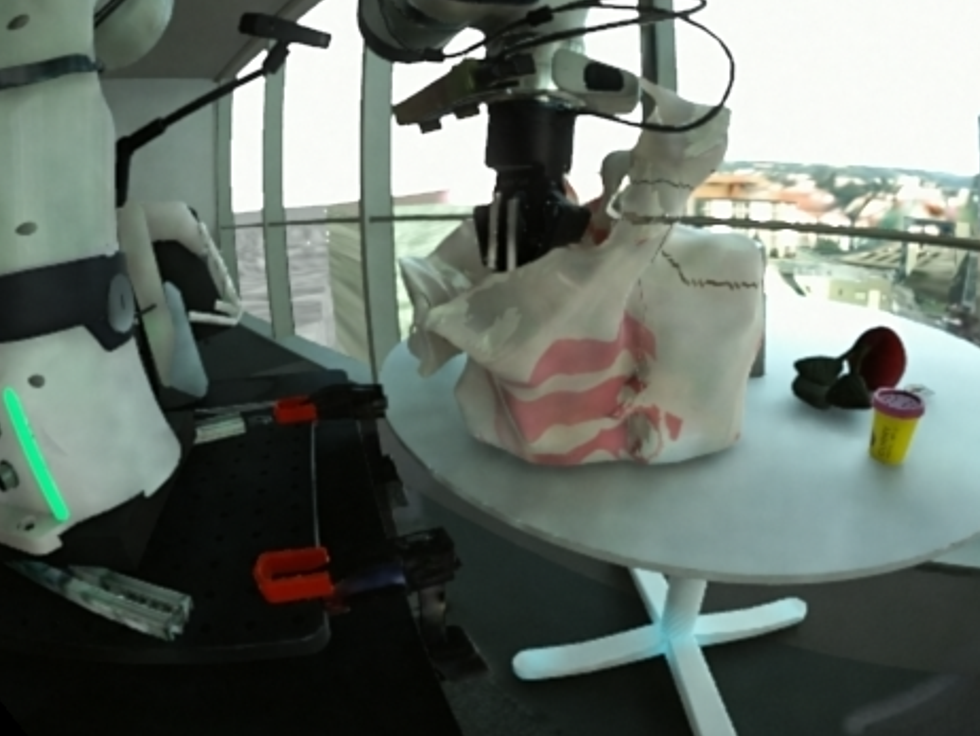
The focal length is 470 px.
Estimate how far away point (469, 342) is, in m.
0.295
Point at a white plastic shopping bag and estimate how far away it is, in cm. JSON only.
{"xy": [569, 314], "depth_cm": 28.4}
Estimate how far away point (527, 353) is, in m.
0.291
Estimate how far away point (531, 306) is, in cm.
28.6
